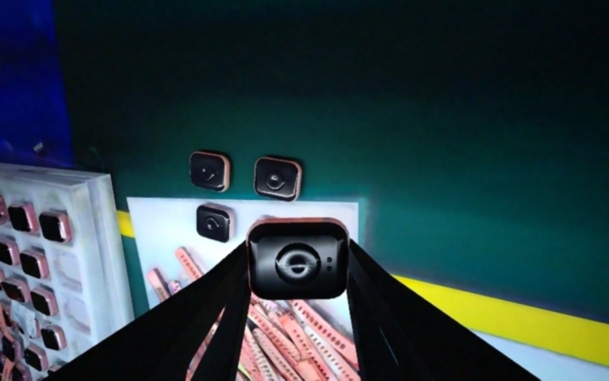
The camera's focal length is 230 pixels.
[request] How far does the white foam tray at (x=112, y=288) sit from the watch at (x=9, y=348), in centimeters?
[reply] 28
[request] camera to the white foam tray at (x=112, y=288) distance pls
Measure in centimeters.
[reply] 31
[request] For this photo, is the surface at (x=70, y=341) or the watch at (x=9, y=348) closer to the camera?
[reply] surface at (x=70, y=341)
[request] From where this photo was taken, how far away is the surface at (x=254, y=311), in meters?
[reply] 0.24
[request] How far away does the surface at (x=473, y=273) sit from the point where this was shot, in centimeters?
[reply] 18
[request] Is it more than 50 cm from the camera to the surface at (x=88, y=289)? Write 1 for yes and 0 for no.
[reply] 0
